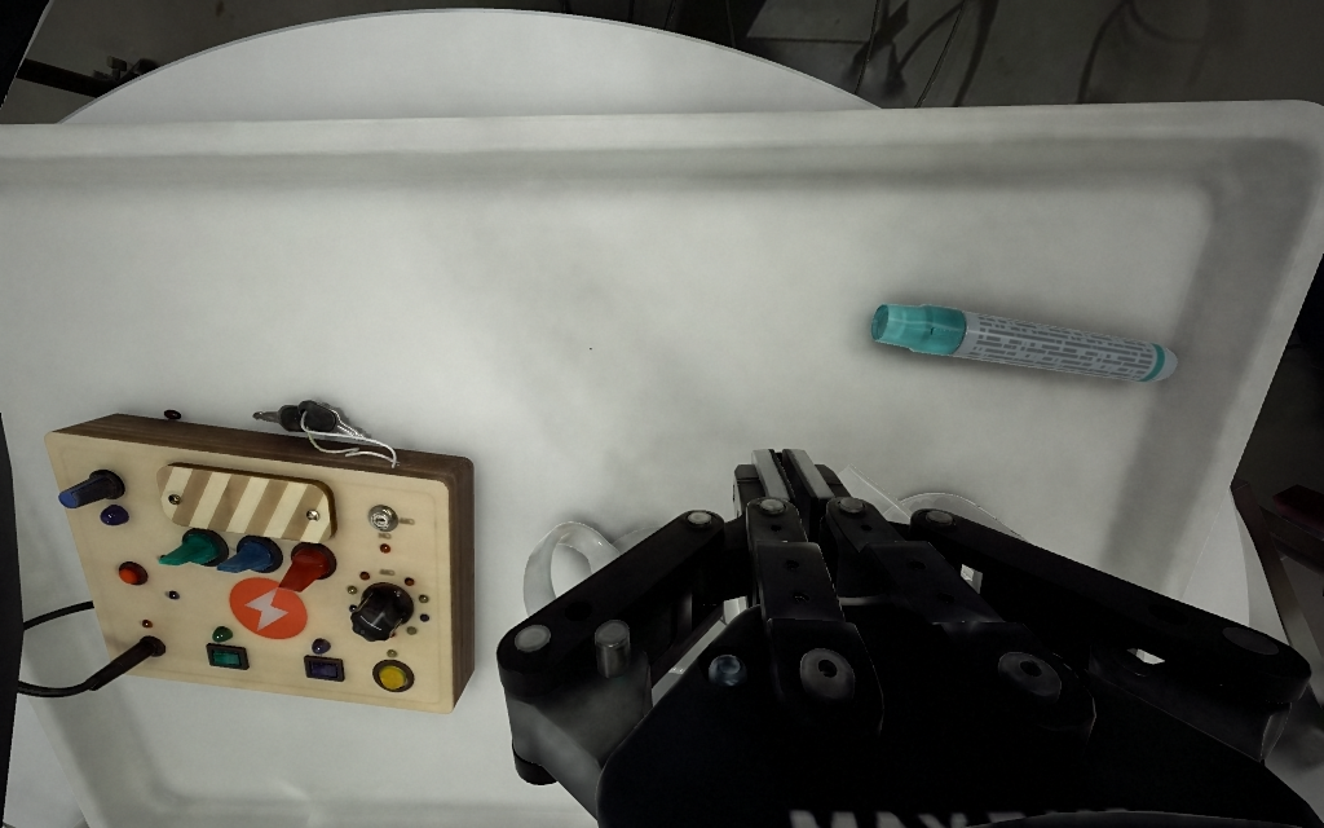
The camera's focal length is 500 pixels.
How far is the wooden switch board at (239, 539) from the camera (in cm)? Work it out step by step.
Actual size ~ 20.2 cm
Endpoints: (68, 518), (474, 569)
Apparent size = sqrt((474 - 68)**2 + (569 - 518)**2) = 409 px
Depth = focal length * actual size / apparent size = 500 * 20.2 / 409 = 24.7 cm
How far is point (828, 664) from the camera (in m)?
0.07
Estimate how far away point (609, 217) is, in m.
0.23
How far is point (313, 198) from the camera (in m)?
0.23
